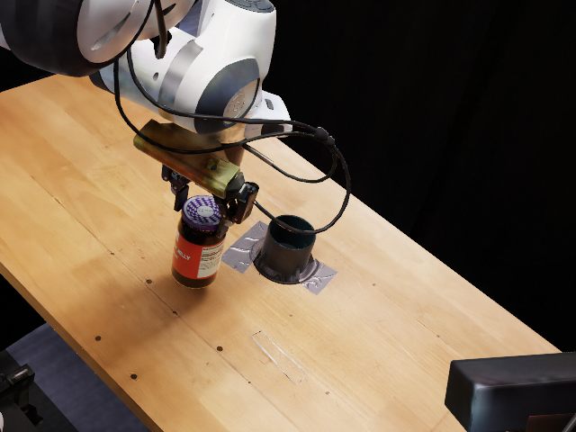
how far between the dark jar at (189, 249) and the black holder at (289, 263)
A. 0.60m B. 0.42m C. 0.29m D. 0.20m
Answer: D
Report the depth value at point (208, 230).
A. 1.06m B. 0.54m C. 0.27m
Answer: A
Give me the direct distance from point (114, 252) to point (313, 32).
A. 0.43m B. 0.25m C. 0.75m D. 1.32m
Answer: C
